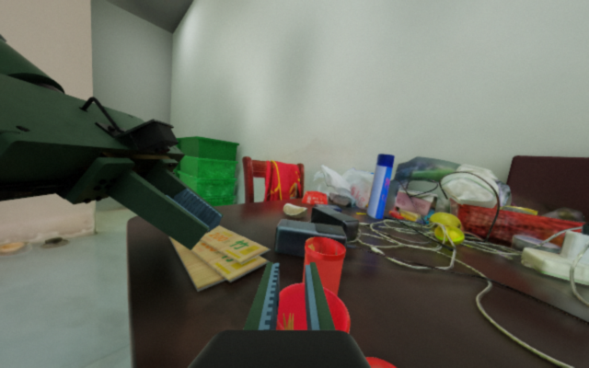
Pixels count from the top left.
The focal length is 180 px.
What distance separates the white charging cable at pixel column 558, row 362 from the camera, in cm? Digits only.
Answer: 17.0
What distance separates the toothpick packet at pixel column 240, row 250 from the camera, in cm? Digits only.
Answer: 28.8
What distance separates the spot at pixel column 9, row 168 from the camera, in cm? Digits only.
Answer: 9.1
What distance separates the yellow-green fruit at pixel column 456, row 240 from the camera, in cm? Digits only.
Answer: 43.5
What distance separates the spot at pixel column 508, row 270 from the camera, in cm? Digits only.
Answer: 35.4
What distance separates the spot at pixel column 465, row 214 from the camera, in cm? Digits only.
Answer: 52.7
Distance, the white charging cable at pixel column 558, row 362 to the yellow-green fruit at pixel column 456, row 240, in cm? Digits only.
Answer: 30.4
